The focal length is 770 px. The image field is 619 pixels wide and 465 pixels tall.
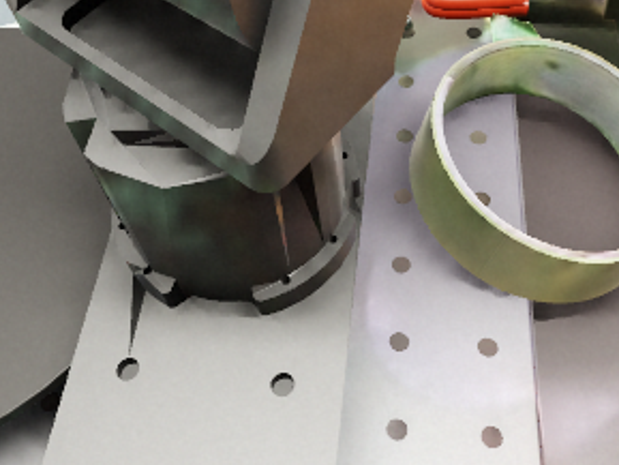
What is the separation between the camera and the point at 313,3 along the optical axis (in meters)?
0.12

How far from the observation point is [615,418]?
0.748 ft

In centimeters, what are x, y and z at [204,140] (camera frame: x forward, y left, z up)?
(14.3, 2.0, 1.7)

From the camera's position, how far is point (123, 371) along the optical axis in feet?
0.67

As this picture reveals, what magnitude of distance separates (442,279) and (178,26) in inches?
4.68

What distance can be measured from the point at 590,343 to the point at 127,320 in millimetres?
138

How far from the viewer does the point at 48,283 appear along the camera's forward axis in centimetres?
21.9

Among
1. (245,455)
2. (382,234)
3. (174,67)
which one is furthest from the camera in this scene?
(382,234)

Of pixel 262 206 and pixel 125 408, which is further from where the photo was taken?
pixel 125 408

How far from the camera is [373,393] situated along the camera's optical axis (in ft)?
0.74

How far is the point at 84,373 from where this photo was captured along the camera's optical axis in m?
0.20

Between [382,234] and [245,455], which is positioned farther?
[382,234]

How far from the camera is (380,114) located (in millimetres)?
276

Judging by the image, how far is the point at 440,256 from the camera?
0.804ft

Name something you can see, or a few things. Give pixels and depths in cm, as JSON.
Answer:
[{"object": "tape roll", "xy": [497, 262], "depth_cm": 22.5}]

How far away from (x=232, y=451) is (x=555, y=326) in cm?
11.2

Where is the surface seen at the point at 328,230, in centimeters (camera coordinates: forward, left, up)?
(19.9, -0.5, 0.1)

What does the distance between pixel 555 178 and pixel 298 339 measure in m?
0.12
